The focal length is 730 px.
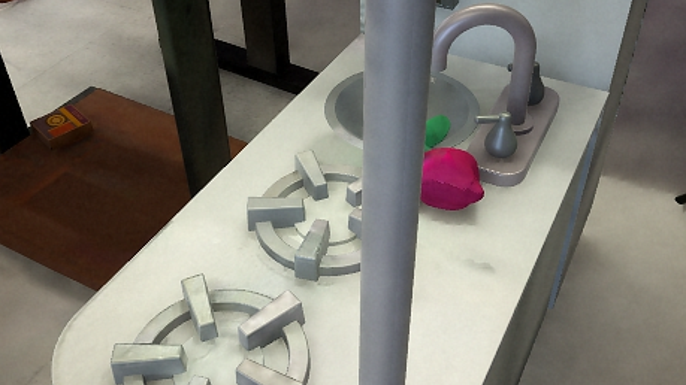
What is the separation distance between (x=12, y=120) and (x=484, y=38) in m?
0.94

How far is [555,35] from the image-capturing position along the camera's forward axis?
77.5 centimetres

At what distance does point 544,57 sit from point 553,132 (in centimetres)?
11.0

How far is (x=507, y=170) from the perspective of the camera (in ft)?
2.18

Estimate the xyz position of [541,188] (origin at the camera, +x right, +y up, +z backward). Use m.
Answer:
(0.182, 0.003, -0.668)

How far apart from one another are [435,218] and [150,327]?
25.6 cm

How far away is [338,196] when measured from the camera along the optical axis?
65.9 cm

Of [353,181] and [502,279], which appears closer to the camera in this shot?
[502,279]

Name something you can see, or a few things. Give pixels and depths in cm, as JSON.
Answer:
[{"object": "toy faucet handle", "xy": [498, 145], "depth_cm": 66.6}, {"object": "small carton", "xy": [69, 126], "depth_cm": 137.9}]

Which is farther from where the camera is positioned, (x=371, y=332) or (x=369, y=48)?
(x=371, y=332)

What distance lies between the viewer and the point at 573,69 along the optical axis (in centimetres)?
79.0

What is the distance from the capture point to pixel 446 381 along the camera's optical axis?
519 mm

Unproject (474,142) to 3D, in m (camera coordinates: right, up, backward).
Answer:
(0.126, 0.048, -0.697)

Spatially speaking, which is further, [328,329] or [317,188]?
[317,188]

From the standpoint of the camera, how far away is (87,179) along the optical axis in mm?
1299

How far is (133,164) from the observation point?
132.8cm

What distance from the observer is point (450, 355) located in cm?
53.5

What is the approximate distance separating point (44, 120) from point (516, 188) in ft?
3.41
